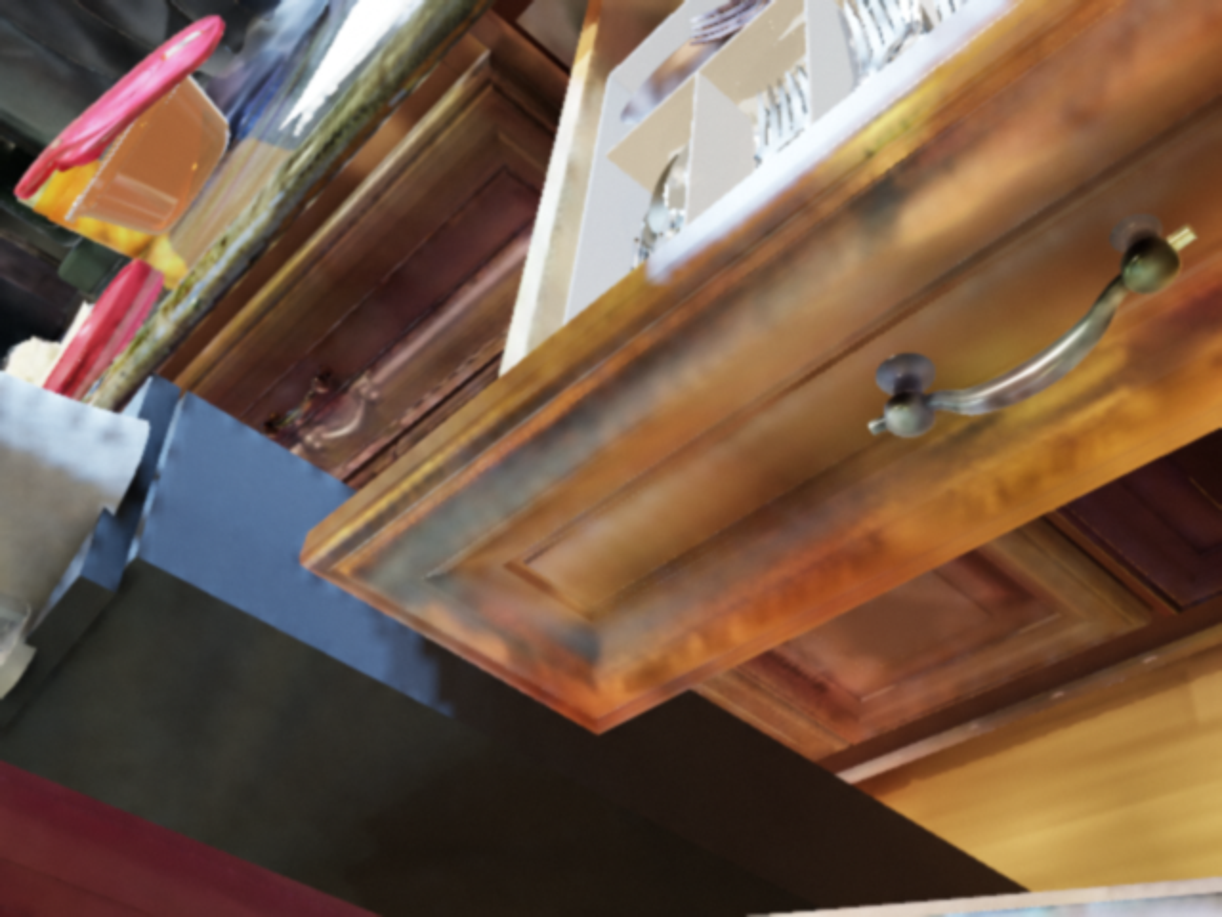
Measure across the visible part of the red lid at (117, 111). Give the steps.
Physical size ≈ 23.4 cm
Edge pixels: (19, 198), (221, 19)
Size in pixels = sqrt((221 - 19)^2 + (198 - 19)^2) = 270 px
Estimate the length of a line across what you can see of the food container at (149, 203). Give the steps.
Physical size ≈ 14.3 cm
Edge pixels: (117, 225), (205, 94)
Size in pixels = sqrt((205 - 117)^2 + (225 - 94)^2) = 158 px
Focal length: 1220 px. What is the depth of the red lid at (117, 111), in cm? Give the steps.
Depth = focal length * physical size / size in pixels = 1220 * 23.4 / 270 = 105.7 cm
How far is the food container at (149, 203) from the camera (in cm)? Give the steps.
Depth = focal length * physical size / size in pixels = 1220 * 14.3 / 158 = 110.4 cm
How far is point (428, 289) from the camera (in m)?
0.876
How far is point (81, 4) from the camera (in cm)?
126.0
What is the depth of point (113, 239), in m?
1.233
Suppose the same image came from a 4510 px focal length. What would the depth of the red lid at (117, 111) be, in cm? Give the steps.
Depth = focal length * physical size / size in pixels = 4510 * 23.4 / 270 = 390.9 cm
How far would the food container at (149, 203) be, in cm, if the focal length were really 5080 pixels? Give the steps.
Depth = focal length * physical size / size in pixels = 5080 * 14.3 / 158 = 459.8 cm
